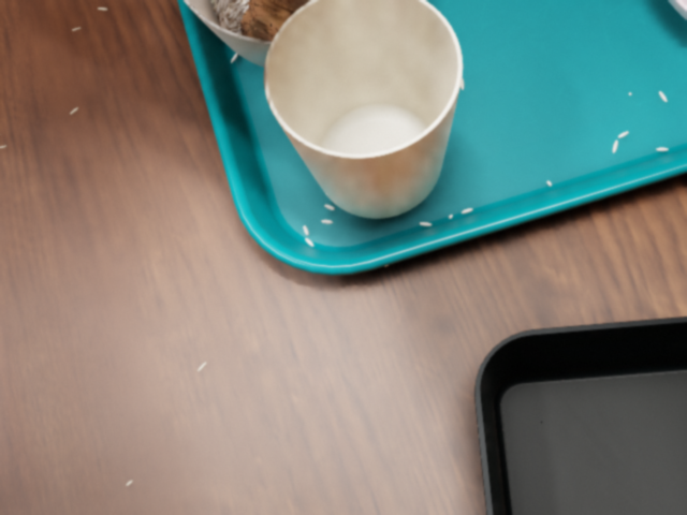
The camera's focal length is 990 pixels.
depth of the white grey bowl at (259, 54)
About 17.7 inches
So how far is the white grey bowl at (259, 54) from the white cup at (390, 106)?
About 2.5 inches
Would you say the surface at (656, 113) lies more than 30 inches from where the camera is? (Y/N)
N
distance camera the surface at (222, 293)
About 17.7 inches
